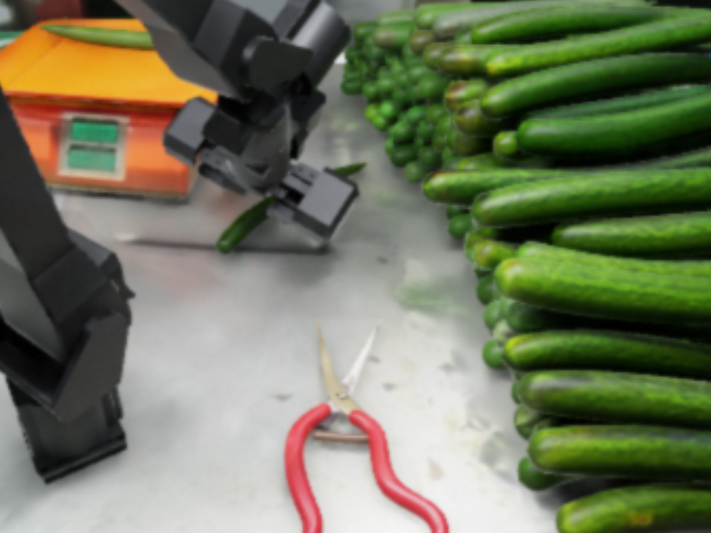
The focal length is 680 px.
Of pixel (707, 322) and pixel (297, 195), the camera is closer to pixel (707, 322).
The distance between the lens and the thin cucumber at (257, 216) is 71.6cm.
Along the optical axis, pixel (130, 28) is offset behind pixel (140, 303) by 23.4cm.
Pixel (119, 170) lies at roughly 73.6cm from the camera.
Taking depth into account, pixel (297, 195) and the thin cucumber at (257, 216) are 10.4cm apart.
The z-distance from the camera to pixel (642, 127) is 57.0cm.
